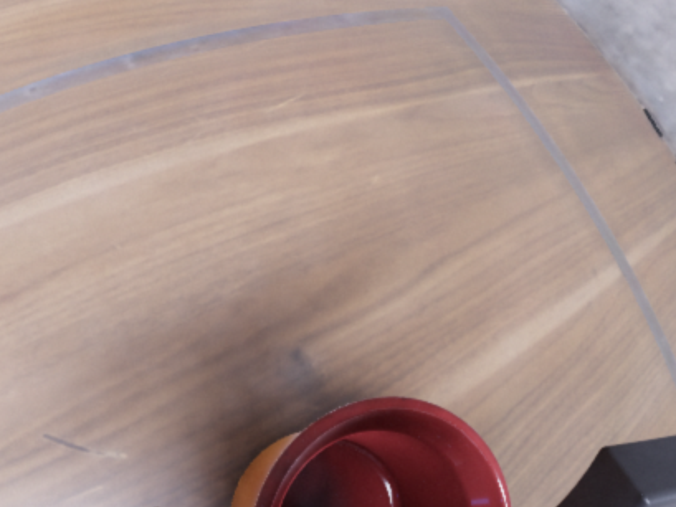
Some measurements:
- Along the viewing direction, how far away is the spot at x=506, y=131 (mm)?
- 355 mm
- What distance separates the spot at x=293, y=38 from the camera (mm)?
- 321 mm
- quick q: the spot at x=152, y=425 under 100 mm from the cam?
- no
- The spot at x=595, y=426 and the spot at x=156, y=428: which one is nearer to the camera?
- the spot at x=156, y=428
- Estimate the camera's range to the spot at x=518, y=35. Measure in mm.
- 432 mm
- Find the depth of the spot at x=384, y=116. Measure in mm.
- 315 mm
